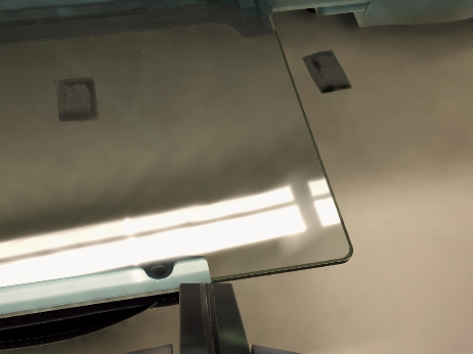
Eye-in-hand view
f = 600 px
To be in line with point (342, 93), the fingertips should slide 79 mm to the right.
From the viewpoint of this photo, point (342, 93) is 318 mm away.
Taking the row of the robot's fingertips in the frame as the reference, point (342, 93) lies above it.
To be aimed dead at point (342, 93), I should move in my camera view up.
